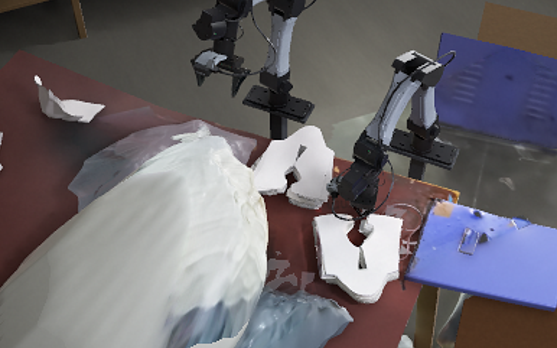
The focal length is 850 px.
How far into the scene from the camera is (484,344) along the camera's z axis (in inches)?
82.99

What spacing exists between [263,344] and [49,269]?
560 mm

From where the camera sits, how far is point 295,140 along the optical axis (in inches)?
98.15

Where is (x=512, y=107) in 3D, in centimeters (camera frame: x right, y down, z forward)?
(104.0, -29.4, 379.0)

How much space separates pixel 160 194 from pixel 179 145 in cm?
23.7

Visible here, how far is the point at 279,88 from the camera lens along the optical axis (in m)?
2.527

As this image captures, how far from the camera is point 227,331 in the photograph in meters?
2.042

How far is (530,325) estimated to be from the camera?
84.33 inches

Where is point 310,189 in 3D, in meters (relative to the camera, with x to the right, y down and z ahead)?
(0.090, 0.044, 2.372)

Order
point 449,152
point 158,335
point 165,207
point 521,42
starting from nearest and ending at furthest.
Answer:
point 158,335, point 165,207, point 449,152, point 521,42

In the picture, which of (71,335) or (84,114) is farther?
(84,114)

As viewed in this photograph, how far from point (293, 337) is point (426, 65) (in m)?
0.740

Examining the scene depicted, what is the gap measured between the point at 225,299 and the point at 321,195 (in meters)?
0.463

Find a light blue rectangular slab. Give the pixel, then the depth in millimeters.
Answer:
(517,251), 2263 millimeters

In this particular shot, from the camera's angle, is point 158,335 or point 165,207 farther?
point 165,207

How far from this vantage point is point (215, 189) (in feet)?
7.103

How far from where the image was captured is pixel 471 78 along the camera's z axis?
3740 mm

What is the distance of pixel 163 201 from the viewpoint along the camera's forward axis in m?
2.157
